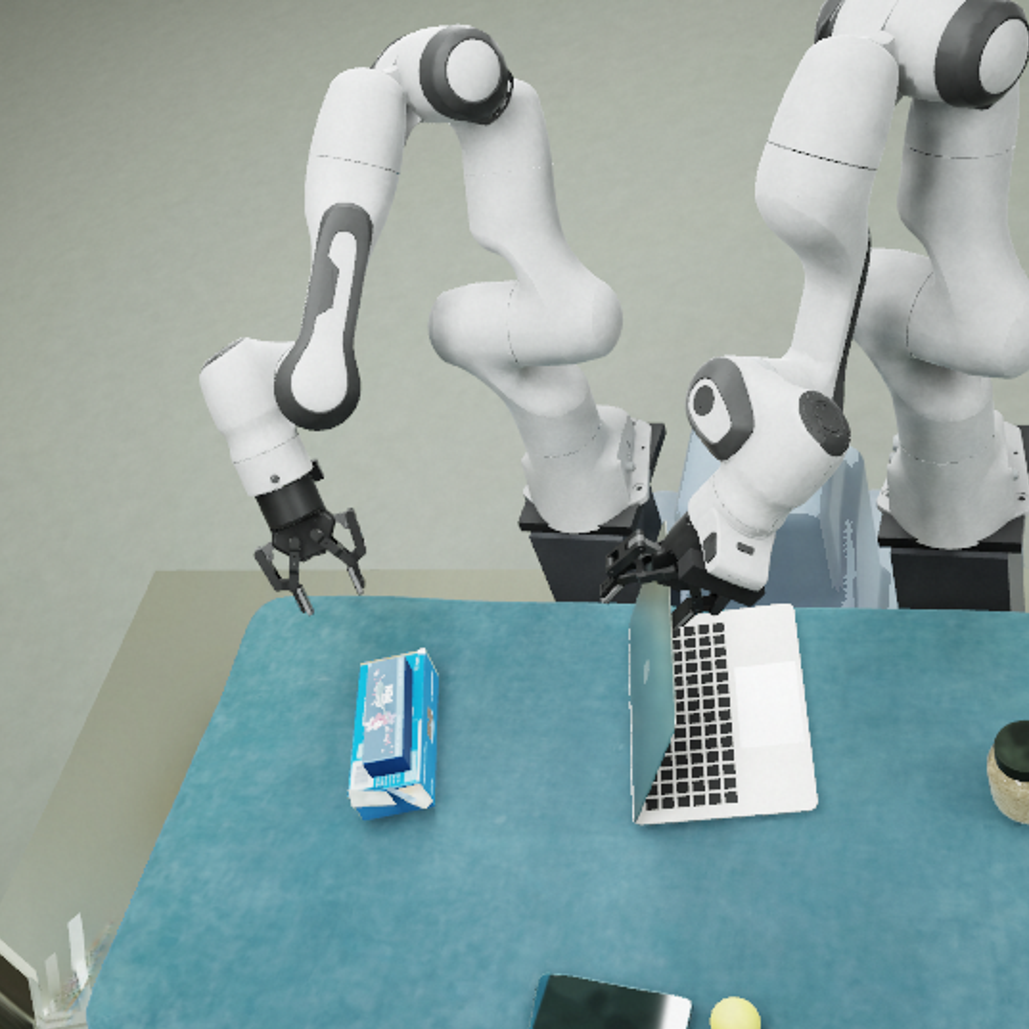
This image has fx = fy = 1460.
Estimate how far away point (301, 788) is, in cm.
195.6
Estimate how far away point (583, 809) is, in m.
1.787
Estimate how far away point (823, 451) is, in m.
1.429
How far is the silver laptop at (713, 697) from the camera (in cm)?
176.0
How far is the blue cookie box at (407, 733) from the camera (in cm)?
190.5
